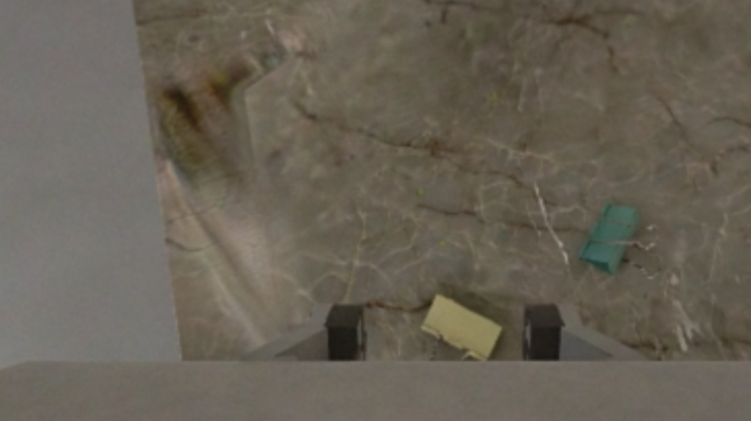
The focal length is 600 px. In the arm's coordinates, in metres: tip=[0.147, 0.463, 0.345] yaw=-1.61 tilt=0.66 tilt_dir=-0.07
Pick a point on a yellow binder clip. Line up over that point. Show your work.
Yellow binder clip: at (483, 337)
Spot straight below the gripper: (436, 392)
Error right in the picture ≈ 0.033 m
Error up in the picture ≈ 0.034 m
Picture right, in the arm's axes = (cos(yaw), sin(yaw)) = (cos(-1.61), sin(-1.61)) = (-0.039, -0.999)
Picture up, in the arm's axes = (-sin(yaw), cos(yaw)) = (0.999, -0.039)
Move = error right × picture right + error up × picture up = 0.033 × (-0.039, -0.999) + 0.034 × (0.999, -0.039) = (0.033, -0.034) m
Goal = tip + move = (0.147, 0.463) + (0.033, -0.034) = (0.180, 0.429) m
Length of the move = √(0.033² + (-0.034)²) = 0.047 m
Lined up before moving (within 0.02 m)? 0.047 ≥ 0.02, so no
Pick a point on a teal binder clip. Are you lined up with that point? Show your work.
Teal binder clip: at (626, 219)
Spot straight below the gripper: (436, 392)
Error right in the picture ≈ 0.139 m
Error up in the picture ≈ 0.117 m
Picture right, in the arm's axes = (cos(yaw), sin(yaw)) = (cos(-1.61), sin(-1.61)) = (-0.039, -0.999)
Picture up, in the arm's axes = (-sin(yaw), cos(yaw)) = (0.999, -0.039)
Move = error right × picture right + error up × picture up = 0.139 × (-0.039, -0.999) + 0.117 × (0.999, -0.039) = (0.111, -0.143) m
Goal = tip + move = (0.147, 0.463) + (0.111, -0.143) = (0.258, 0.320) m
Length of the move = √(0.111² + (-0.143)²) = 0.181 m
Lined up (within 0.02 m)? 0.181 ≥ 0.02, so no
